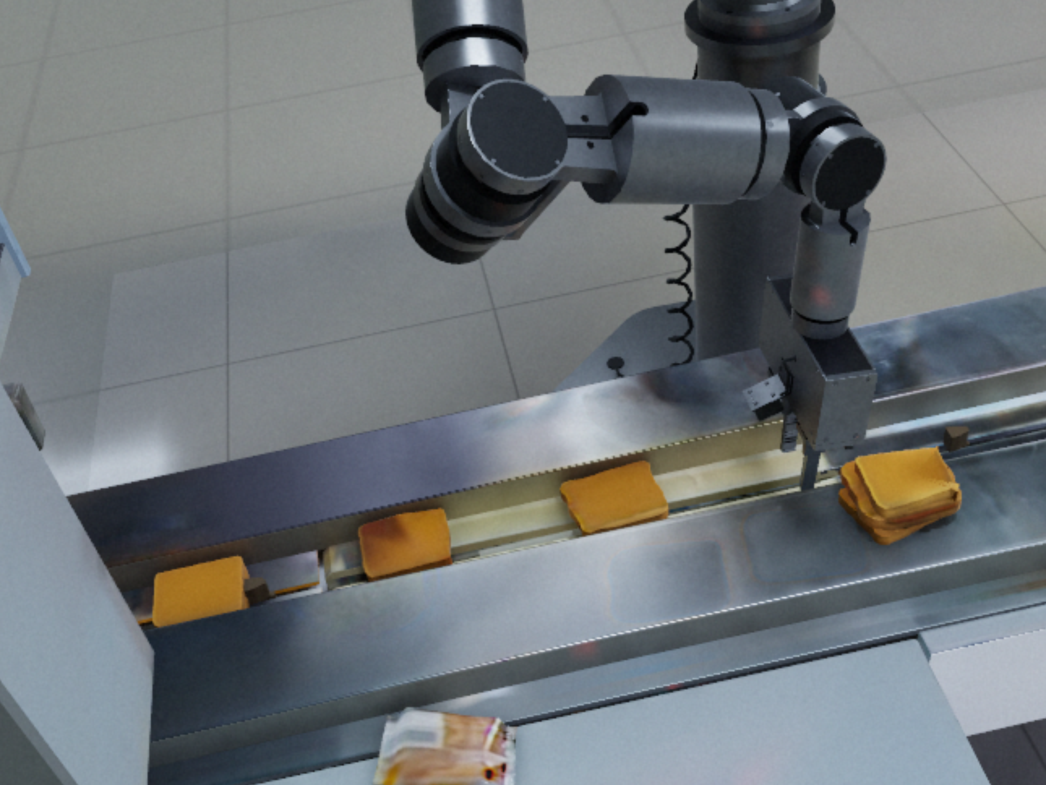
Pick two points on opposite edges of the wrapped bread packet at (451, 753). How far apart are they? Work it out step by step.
Real span ≈ 11.3 cm
Endpoints: (379, 751), (515, 756)
Span in the image = √((515 - 379)² + (756 - 751)²) = 136 px
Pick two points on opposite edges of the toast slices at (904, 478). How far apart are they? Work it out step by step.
Real span ≈ 7.7 cm
Endpoints: (864, 489), (947, 468)
Span in the image = √((947 - 864)² + (489 - 468)²) = 86 px
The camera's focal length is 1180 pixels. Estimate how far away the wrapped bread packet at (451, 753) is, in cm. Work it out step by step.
Depth = focal length · real span / span in the image = 1180 · 11.3 / 136 = 98.0 cm
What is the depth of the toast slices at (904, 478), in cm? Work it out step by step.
Depth = focal length · real span / span in the image = 1180 · 7.7 / 86 = 105.7 cm
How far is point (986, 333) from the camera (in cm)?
123.4
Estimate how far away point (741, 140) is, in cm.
82.0
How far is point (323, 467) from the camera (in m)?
1.203
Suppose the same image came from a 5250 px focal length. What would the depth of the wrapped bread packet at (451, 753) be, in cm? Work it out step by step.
Depth = focal length · real span / span in the image = 5250 · 11.3 / 136 = 436.2 cm
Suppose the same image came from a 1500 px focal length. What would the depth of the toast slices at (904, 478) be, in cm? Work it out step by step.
Depth = focal length · real span / span in the image = 1500 · 7.7 / 86 = 134.3 cm
